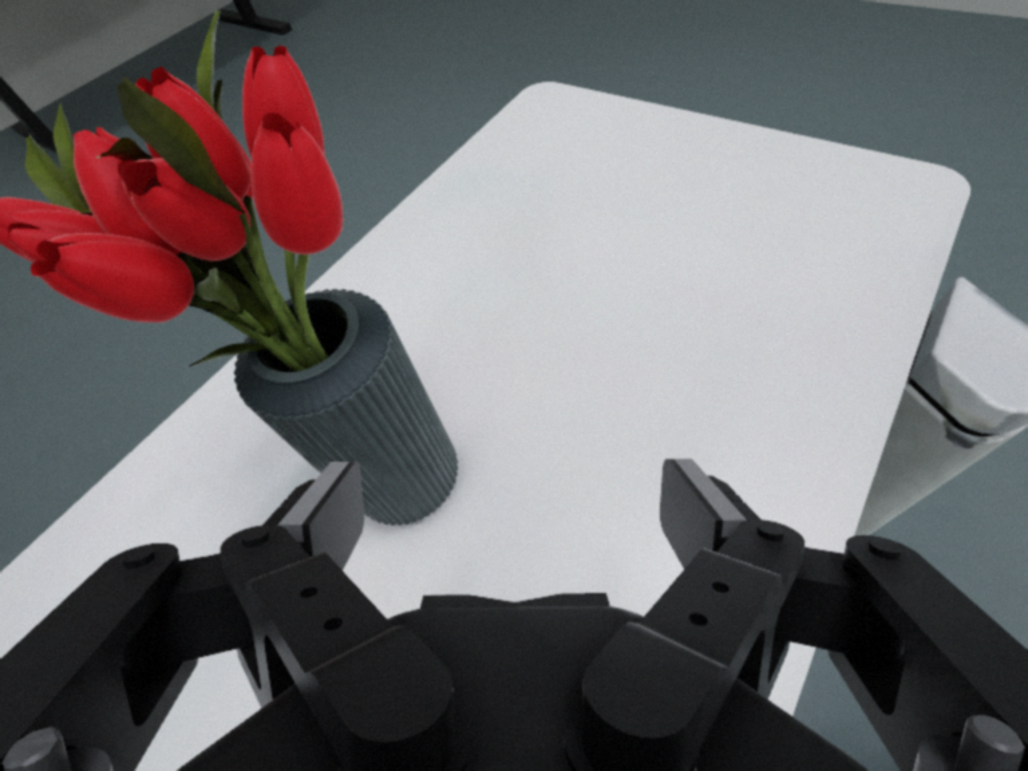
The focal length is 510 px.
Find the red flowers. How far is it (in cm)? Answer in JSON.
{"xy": [166, 225], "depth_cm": 19.0}
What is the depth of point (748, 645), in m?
0.070
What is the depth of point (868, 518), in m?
0.697
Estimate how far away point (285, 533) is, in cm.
10.2
